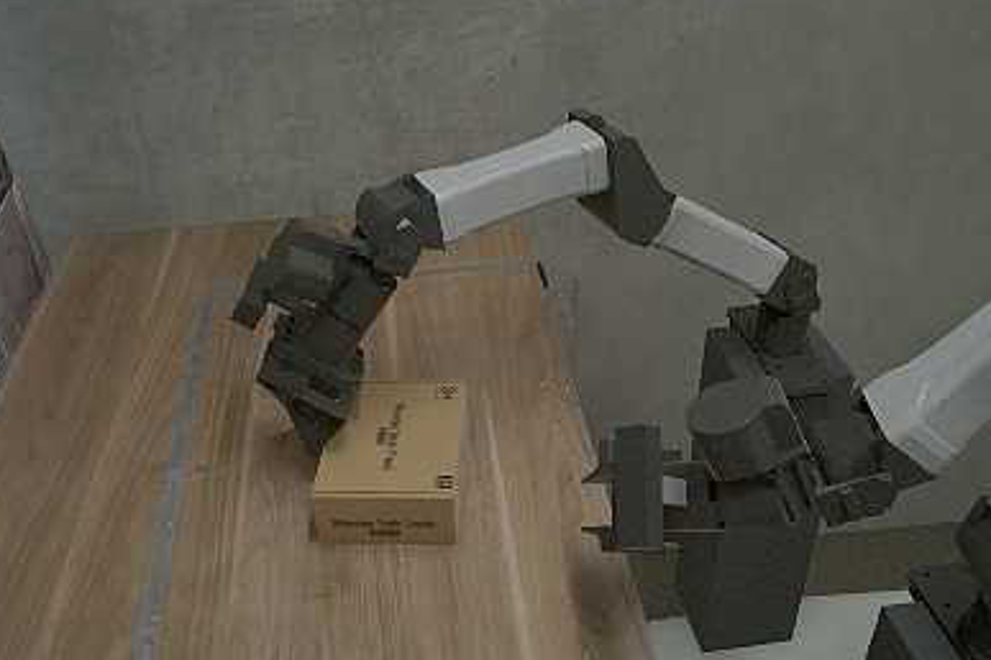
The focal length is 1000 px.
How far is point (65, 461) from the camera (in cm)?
115.1
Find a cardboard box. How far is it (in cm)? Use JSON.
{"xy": [408, 464], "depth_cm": 101.4}
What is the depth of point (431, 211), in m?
0.927
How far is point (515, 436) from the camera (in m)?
1.152
